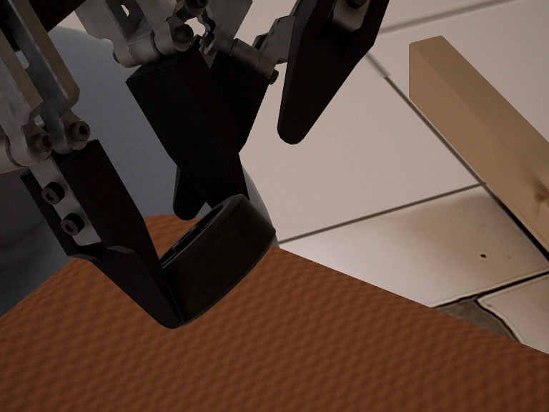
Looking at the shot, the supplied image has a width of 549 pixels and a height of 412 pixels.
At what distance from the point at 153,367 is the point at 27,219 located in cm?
41.2

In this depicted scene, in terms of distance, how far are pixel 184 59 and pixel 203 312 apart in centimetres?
7.2

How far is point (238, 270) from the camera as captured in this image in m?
0.434

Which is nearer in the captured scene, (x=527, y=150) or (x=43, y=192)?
(x=43, y=192)

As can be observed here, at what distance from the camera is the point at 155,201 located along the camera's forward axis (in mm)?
1116

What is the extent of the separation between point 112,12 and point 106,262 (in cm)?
7.2

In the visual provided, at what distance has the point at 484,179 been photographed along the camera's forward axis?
5.135 ft

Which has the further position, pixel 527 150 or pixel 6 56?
pixel 527 150

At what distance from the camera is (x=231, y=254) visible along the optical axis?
43.4 centimetres

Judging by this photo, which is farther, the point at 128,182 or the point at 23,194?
the point at 128,182

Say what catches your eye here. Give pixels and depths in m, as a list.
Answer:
- small black wheel (227, 260): 0.434 m

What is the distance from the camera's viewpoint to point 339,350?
678 millimetres

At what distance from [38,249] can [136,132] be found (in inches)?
6.14

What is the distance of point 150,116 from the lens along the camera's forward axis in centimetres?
46.0

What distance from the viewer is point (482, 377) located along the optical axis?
0.660 metres

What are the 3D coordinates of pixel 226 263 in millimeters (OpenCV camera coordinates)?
(-13, 16, 434)

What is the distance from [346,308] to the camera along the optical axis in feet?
2.297

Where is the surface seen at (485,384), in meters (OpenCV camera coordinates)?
(0.087, 0.074, 0.657)
